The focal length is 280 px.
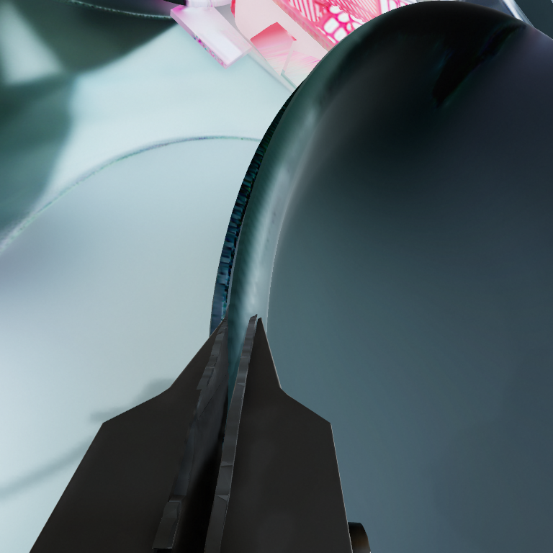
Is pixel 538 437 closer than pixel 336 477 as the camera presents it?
No

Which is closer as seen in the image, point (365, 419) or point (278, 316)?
point (278, 316)

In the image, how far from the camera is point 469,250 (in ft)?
0.717

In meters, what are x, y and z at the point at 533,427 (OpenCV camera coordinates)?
(0.184, 0.108, 0.201)

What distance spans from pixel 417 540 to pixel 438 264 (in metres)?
0.164

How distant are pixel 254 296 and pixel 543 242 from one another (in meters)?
0.272

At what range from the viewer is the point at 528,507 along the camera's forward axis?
0.177m

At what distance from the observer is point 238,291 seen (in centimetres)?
6.1

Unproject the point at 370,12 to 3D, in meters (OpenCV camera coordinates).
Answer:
(0.068, -0.192, 0.204)

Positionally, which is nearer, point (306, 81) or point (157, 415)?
point (157, 415)

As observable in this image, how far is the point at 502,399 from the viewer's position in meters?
0.203

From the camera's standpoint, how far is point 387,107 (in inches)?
5.75

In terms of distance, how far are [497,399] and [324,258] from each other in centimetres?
16.9

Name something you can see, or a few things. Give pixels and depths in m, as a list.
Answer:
- pink edged label (218,42): 0.193 m

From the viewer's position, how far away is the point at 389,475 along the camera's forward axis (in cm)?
15.4

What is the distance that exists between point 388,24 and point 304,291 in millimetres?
111

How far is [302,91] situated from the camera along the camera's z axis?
7.9 centimetres

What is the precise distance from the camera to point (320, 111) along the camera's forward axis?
8.4cm
